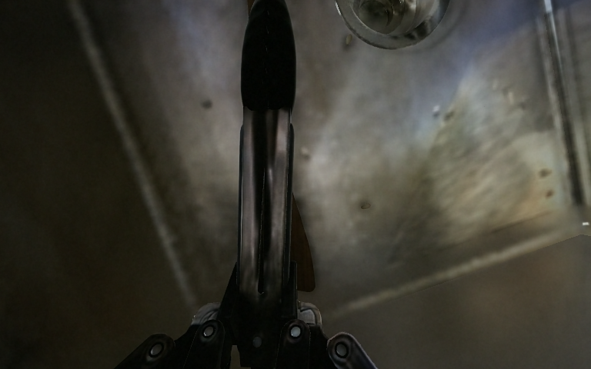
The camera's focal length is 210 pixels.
- the utensil @ (269, 124) depth (from camera): 123 mm
- the point at (442, 71) observed depth: 202 mm
- point-to-point distance the utensil @ (269, 124)–the point at (442, 71): 190 mm
